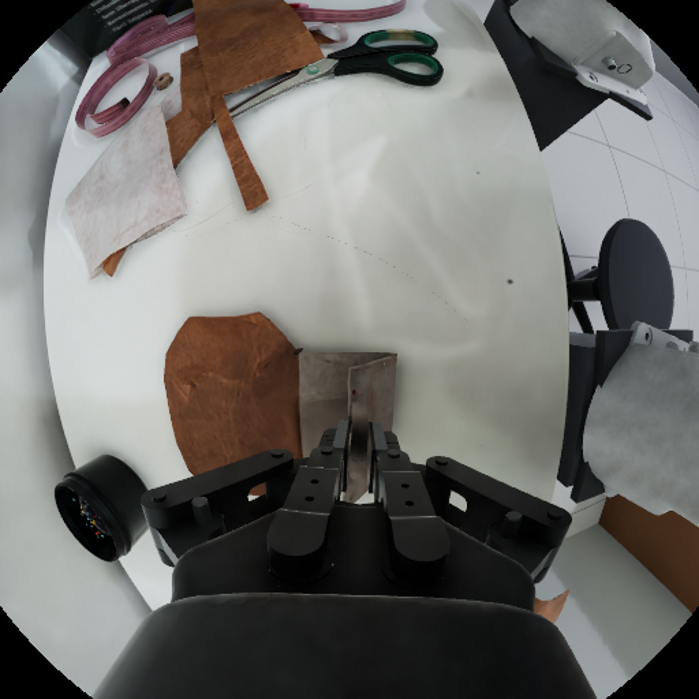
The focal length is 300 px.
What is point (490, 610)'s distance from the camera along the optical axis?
2.1 cm

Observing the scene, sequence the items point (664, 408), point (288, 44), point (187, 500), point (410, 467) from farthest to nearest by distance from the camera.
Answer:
point (288, 44) → point (664, 408) → point (410, 467) → point (187, 500)

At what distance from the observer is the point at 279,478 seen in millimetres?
100

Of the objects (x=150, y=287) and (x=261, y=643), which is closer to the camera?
(x=261, y=643)

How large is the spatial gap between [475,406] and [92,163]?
0.429m

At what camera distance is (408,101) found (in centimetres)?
17.9

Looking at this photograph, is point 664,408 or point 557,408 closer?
point 664,408

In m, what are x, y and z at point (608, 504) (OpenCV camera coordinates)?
(1.357, 0.813, 0.994)

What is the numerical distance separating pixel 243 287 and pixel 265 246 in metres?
0.033

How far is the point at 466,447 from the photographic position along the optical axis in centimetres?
21.1

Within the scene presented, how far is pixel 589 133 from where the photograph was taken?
2.674 feet

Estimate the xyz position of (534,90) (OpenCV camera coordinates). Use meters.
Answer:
(0.234, -0.327, 0.223)

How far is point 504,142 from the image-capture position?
182mm

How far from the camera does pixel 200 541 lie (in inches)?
2.43

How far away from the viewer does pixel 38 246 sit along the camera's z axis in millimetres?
184

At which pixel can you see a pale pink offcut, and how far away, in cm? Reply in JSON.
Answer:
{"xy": [135, 205], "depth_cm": 18.0}

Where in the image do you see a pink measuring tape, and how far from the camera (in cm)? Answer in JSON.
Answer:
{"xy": [131, 108], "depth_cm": 16.6}

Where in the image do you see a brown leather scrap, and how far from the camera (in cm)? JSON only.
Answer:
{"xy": [227, 41], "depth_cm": 15.6}

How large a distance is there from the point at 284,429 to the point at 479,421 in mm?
146

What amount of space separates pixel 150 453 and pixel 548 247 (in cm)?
37.9
